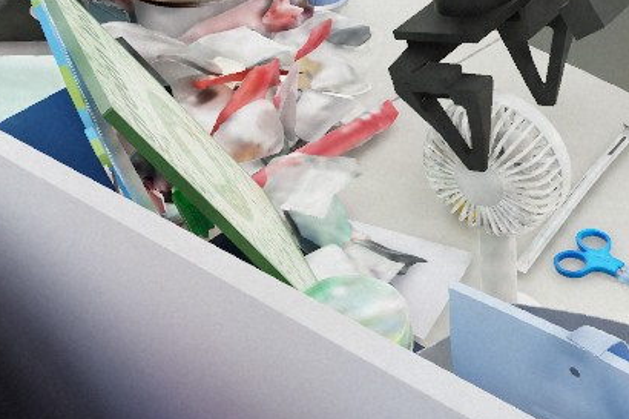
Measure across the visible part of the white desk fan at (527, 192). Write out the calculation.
Physical size ≈ 8.5 cm
Edge pixels: (468, 222), (570, 171)
Size in pixels = sqrt((570 - 468)^2 + (222 - 171)^2) = 114 px
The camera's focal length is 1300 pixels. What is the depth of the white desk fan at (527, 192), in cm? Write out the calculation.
Depth = focal length * physical size / size in pixels = 1300 * 8.5 / 114 = 96.9 cm
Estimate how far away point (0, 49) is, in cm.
138.3
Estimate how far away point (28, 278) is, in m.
0.87
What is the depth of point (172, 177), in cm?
81.7
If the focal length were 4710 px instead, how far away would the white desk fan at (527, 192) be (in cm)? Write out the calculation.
Depth = focal length * physical size / size in pixels = 4710 * 8.5 / 114 = 351.2 cm
